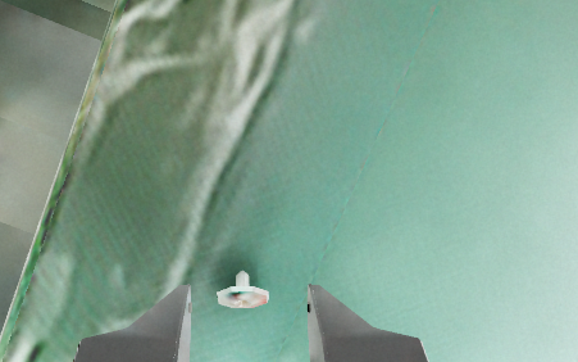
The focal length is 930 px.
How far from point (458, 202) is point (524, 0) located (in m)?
0.035

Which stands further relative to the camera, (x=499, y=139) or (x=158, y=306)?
(x=499, y=139)

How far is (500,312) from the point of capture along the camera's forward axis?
167 millimetres

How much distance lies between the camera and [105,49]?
0.495ft

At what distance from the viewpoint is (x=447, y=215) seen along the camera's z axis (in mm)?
161

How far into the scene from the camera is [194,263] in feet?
0.531

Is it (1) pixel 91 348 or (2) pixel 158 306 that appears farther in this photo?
(2) pixel 158 306

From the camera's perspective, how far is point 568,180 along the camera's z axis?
0.160 meters

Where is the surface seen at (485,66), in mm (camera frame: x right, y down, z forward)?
(32, -19, 154)

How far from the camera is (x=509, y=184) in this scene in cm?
16.0

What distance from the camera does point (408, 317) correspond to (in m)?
0.166

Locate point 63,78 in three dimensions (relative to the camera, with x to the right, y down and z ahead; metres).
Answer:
(-0.153, -0.069, 0.624)

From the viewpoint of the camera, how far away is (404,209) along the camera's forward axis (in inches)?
6.31

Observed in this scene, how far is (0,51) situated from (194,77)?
0.509 m

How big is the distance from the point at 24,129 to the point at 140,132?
1.191 feet

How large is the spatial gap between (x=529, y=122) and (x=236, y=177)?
5.0 cm

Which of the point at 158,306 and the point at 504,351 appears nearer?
the point at 158,306
